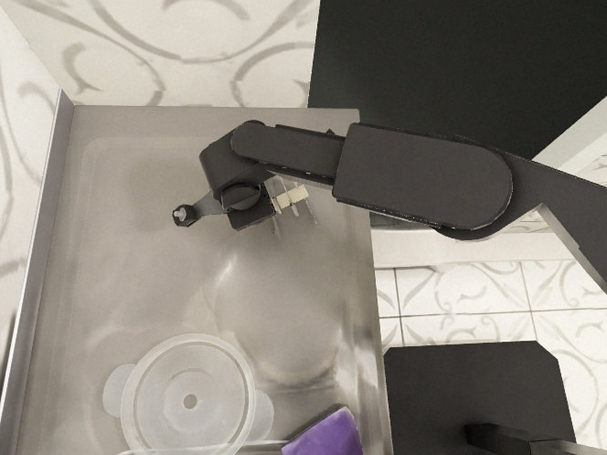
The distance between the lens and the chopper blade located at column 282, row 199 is 73.4 centimeters.
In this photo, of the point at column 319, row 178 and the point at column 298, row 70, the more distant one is the point at column 298, row 70.
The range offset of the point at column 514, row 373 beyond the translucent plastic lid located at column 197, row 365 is 67.5 centimeters.
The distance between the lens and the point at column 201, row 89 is 79.2 centimeters.
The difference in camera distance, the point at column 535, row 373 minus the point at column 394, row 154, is 94.0 centimeters.
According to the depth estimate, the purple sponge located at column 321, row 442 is 64.7 centimeters from the camera.
